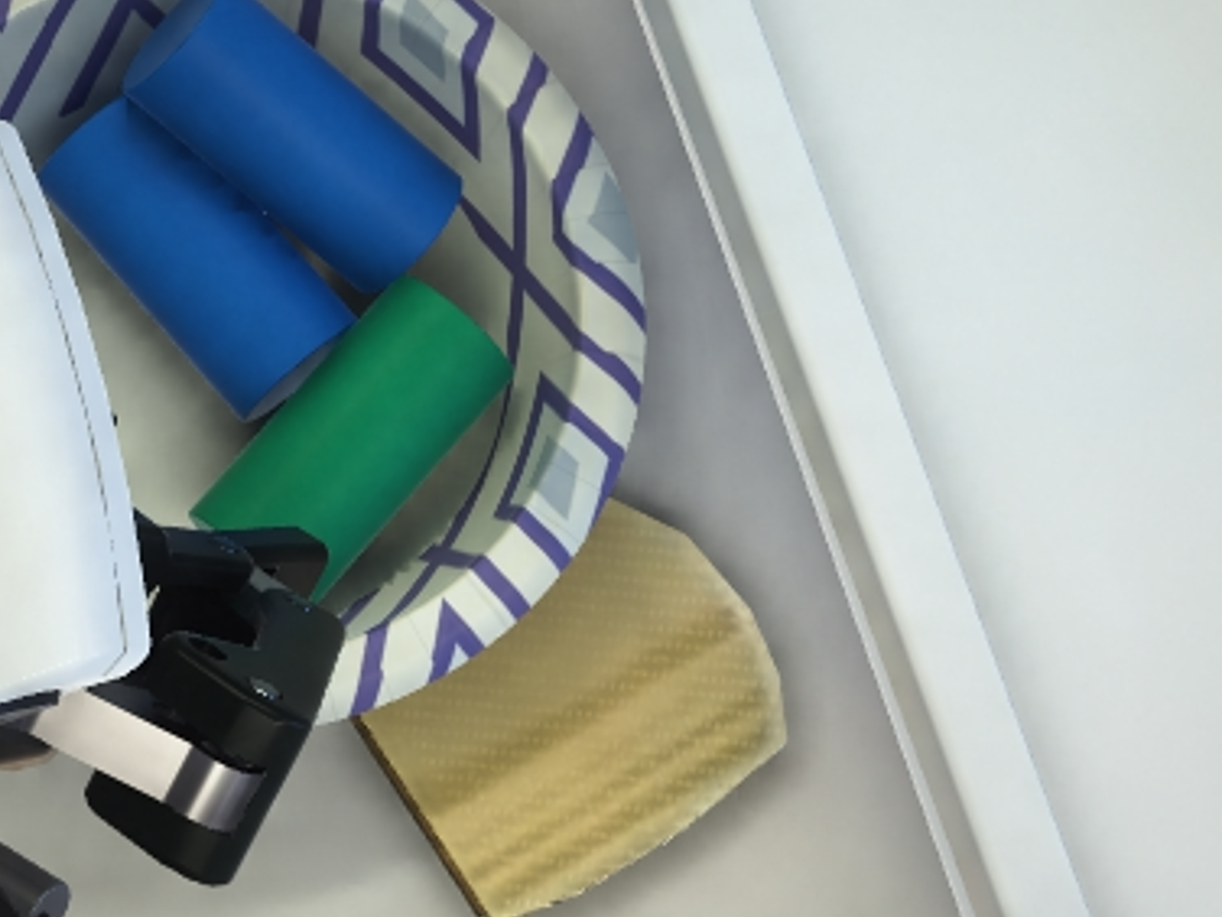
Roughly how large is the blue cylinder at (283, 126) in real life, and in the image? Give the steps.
Real size: about 6.3 cm
Edge pixels: (162, 22), (428, 250)
Apparent size = sqrt((428 - 162)^2 + (250 - 22)^2) = 350 px
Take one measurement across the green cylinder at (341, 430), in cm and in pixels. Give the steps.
Real size: about 2.8 cm
Edge pixels: (296, 390), (412, 491)
Apparent size = sqrt((412 - 296)^2 + (491 - 390)^2) = 154 px
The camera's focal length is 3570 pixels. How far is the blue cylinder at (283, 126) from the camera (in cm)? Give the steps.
Depth = focal length * real size / apparent size = 3570 * 6.3 / 350 = 64.3 cm
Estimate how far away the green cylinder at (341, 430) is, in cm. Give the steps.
Depth = focal length * real size / apparent size = 3570 * 2.8 / 154 = 64.9 cm
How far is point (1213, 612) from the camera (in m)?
0.559
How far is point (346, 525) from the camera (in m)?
0.633
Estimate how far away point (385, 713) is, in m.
0.649
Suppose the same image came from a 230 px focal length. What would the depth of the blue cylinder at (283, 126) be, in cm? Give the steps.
Depth = focal length * real size / apparent size = 230 * 6.3 / 350 = 4.1 cm
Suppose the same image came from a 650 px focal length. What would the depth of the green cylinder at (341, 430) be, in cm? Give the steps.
Depth = focal length * real size / apparent size = 650 * 2.8 / 154 = 11.8 cm
